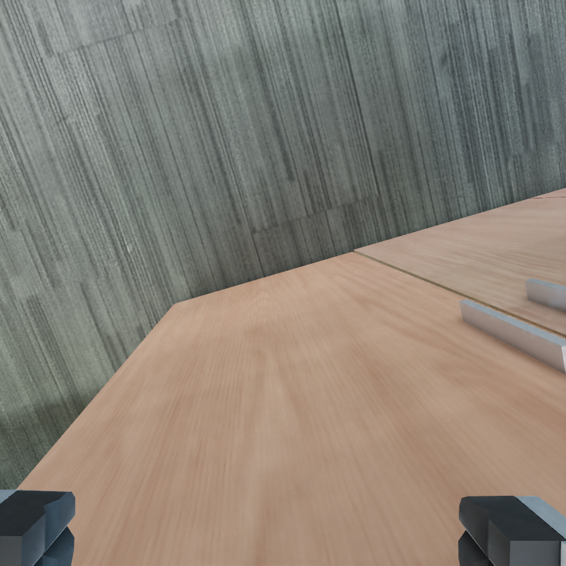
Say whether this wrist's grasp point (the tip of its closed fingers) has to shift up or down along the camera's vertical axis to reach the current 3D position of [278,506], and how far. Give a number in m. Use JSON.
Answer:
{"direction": "down", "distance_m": 0.072}

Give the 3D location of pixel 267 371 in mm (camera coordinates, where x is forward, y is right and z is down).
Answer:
(402, -16, 89)

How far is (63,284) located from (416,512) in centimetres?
99.4

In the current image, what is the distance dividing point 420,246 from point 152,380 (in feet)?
1.822

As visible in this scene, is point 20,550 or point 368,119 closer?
point 20,550

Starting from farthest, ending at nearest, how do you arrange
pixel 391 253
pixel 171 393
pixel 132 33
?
1. pixel 132 33
2. pixel 391 253
3. pixel 171 393

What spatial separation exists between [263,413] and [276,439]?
4.2cm

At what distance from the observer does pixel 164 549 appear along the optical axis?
8.33 inches

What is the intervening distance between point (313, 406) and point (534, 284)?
238 mm

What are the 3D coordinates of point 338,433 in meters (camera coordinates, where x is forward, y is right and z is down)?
(0.268, 0.037, 0.101)

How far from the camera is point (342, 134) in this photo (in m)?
0.962

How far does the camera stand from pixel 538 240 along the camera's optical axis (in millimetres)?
583

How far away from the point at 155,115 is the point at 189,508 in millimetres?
894

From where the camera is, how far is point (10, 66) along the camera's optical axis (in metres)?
0.883

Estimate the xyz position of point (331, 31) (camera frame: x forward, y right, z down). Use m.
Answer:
(0.919, 0.112, -0.578)

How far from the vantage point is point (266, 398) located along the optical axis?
347 millimetres

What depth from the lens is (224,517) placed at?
0.222 m

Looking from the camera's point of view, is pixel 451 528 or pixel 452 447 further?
pixel 452 447

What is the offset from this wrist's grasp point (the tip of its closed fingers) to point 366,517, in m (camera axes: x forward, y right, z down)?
(0.113, 0.043, 0.064)

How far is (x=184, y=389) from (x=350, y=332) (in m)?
0.188

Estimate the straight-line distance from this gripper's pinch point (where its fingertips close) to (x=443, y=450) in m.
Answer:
0.176

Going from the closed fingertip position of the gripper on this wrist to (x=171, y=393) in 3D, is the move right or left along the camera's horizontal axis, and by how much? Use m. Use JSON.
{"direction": "left", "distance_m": 0.114}

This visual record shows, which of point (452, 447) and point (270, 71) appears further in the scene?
point (270, 71)

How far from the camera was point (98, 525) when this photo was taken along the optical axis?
0.805 feet

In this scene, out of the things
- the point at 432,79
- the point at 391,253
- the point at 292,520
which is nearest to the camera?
the point at 292,520

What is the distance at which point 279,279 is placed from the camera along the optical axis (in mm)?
874

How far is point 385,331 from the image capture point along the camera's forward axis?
41.8cm
